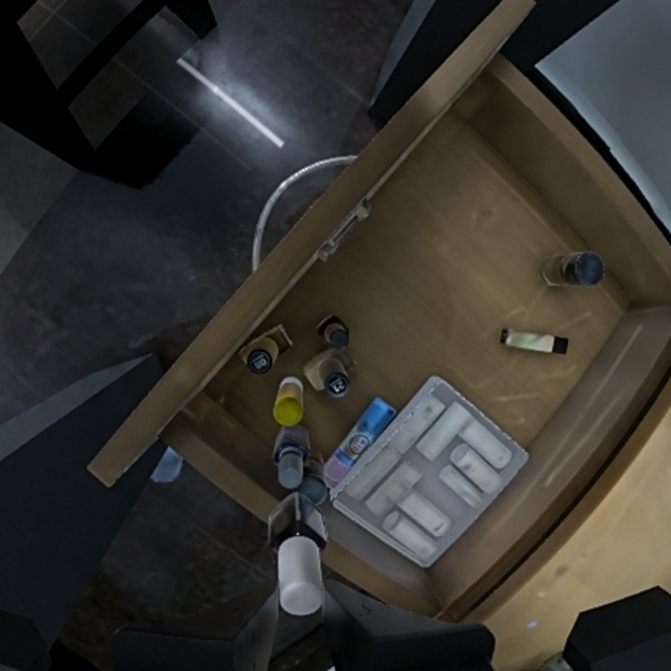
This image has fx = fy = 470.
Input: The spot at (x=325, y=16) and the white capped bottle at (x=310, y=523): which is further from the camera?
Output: Probably the spot at (x=325, y=16).
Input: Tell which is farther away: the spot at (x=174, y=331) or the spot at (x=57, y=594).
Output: The spot at (x=174, y=331) is deeper.
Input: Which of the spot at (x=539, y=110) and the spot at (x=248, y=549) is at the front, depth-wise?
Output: Pretty sure it's the spot at (x=539, y=110).
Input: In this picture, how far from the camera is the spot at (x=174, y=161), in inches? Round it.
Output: 30 inches from the camera.
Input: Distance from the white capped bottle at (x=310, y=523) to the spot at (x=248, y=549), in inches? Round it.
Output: It comes to 31 inches.
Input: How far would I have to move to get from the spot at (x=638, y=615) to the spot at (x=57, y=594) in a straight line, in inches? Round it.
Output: 15 inches or so.
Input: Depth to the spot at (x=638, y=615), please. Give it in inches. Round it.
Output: That's 3 inches.
